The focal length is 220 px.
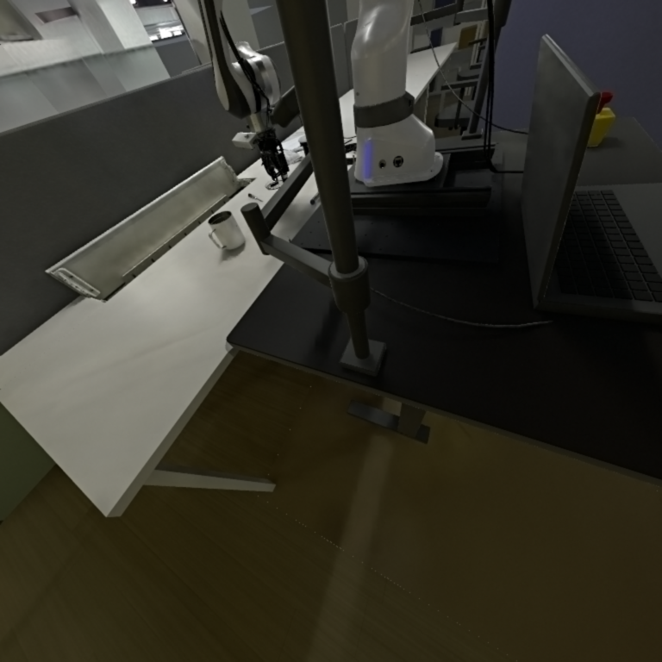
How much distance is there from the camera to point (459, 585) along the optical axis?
0.709 metres

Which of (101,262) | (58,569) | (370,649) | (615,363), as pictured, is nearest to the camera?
(615,363)

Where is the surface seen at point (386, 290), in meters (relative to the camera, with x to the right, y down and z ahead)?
(0.106, -0.076, 0.427)

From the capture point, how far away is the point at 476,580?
70.8 cm

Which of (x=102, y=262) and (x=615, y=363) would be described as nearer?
(x=615, y=363)

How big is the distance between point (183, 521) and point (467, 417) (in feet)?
4.177

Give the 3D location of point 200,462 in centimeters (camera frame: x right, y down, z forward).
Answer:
(-63.8, 64.2, 109.4)

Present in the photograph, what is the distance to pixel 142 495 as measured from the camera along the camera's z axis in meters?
1.059

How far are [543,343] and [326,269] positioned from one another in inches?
12.50

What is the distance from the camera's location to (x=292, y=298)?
0.468 meters

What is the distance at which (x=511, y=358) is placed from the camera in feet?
1.007

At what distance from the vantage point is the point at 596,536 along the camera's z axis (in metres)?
0.711

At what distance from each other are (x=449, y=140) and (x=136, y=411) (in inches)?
48.30

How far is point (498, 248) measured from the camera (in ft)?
1.423

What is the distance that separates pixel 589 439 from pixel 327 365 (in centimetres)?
31.2

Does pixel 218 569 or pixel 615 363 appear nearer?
pixel 615 363

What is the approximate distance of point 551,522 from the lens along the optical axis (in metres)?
0.748
